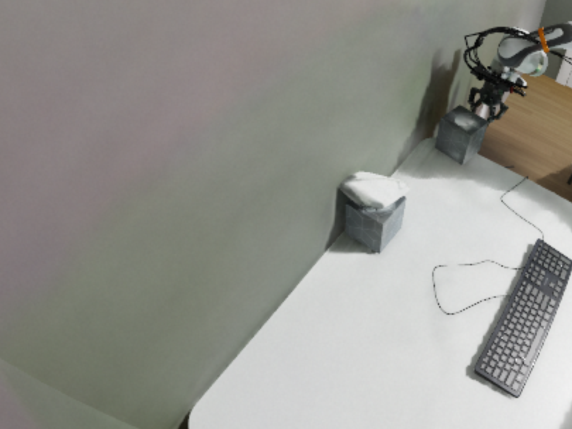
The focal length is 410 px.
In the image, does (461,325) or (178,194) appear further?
(461,325)

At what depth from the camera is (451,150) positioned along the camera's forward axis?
124.9 cm

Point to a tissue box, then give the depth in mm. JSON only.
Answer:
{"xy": [461, 141], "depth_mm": 1192}

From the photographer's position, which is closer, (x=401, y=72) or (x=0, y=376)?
(x=0, y=376)

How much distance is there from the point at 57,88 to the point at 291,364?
0.77 m

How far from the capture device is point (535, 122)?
7.934 ft

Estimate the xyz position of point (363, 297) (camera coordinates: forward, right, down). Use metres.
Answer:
(0.997, 0.193, 0.206)

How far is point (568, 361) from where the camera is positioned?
0.80m

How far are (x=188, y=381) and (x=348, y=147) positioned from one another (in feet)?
2.06

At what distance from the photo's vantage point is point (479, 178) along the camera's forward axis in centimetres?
120.4

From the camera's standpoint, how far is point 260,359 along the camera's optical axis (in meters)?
0.93

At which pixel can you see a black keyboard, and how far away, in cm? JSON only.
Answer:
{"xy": [544, 281], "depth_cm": 93.2}

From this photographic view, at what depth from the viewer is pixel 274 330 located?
968mm

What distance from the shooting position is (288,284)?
39.74 inches

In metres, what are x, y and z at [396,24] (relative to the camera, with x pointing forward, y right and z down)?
(0.819, 0.232, -0.423)

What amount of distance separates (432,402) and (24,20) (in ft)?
3.16

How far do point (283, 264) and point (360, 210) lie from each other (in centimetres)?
23.9

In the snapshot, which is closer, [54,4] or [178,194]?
[54,4]

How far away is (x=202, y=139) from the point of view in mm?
549
